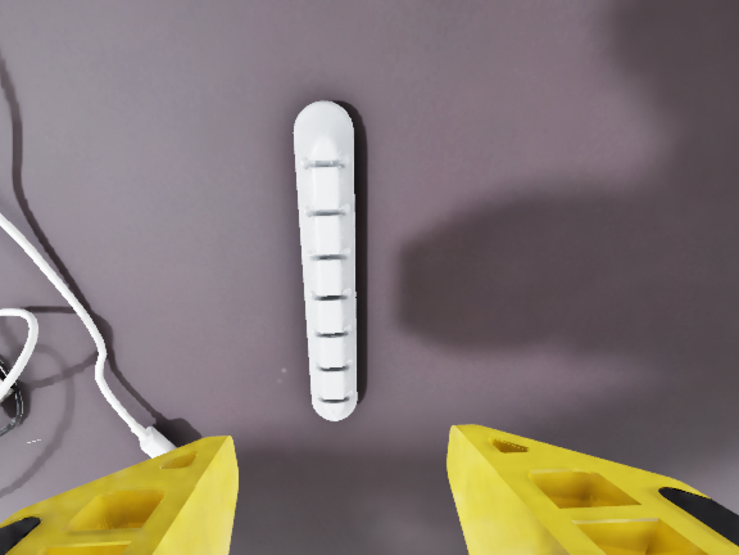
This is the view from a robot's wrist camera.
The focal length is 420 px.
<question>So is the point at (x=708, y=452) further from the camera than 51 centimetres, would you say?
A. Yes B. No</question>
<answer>B. No</answer>
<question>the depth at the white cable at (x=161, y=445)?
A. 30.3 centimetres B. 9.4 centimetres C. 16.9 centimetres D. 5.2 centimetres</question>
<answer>C. 16.9 centimetres</answer>
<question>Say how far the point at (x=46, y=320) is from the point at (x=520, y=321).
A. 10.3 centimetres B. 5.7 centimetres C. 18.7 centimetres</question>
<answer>C. 18.7 centimetres</answer>
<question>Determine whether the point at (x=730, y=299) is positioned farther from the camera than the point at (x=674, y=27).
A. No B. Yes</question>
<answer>B. Yes</answer>
